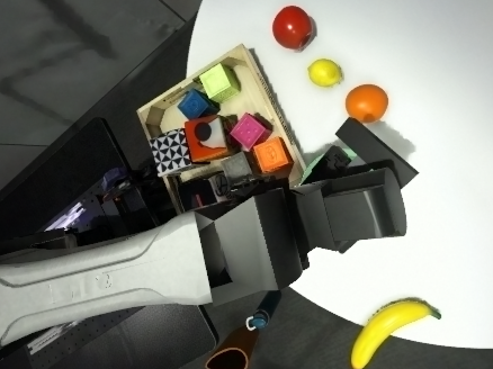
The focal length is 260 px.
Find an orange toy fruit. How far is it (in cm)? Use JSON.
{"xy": [368, 106], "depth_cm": 44.3}
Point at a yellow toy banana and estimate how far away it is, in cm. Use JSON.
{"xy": [409, 314], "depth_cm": 44.8}
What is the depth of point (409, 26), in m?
0.493
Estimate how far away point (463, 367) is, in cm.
107.7
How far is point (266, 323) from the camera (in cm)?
105.2
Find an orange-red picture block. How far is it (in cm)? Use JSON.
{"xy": [209, 135], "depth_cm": 50.0}
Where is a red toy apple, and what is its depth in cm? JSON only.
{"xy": [289, 28], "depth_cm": 48.1}
